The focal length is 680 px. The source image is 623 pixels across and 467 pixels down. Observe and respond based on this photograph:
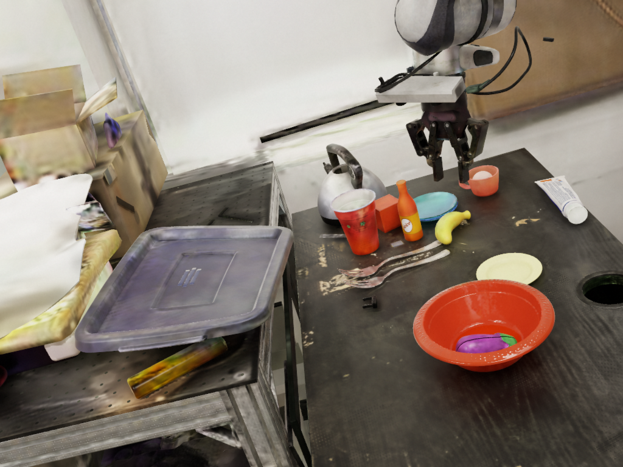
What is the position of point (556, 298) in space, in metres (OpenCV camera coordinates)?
(0.339, 0.090, 0.944)

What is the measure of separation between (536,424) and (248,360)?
0.36 metres

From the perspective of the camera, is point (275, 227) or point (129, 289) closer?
point (129, 289)

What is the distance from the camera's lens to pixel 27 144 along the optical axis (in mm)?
1235

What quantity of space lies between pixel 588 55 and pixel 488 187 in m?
0.55

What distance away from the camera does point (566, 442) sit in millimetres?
730

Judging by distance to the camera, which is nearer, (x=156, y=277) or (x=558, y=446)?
(x=558, y=446)

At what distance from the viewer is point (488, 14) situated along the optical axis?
922 mm

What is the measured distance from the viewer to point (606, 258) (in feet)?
3.26

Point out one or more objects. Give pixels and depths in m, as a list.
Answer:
- red cup [362, 239]: 1.170 m
- dark plastic bin lid [185, 308]: 0.924 m
- yellow banana [444, 235]: 1.135 m
- red bowl [497, 298]: 0.926 m

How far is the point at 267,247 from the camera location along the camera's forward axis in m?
1.10

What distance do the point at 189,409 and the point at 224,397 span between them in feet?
0.16

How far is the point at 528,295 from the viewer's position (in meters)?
0.89

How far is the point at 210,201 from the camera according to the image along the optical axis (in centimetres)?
140.8

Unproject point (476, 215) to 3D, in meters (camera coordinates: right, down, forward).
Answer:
(0.292, -0.032, 1.204)

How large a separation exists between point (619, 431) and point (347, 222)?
1.822ft

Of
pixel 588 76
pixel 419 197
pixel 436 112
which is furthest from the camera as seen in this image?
pixel 588 76

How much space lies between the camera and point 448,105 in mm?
1057
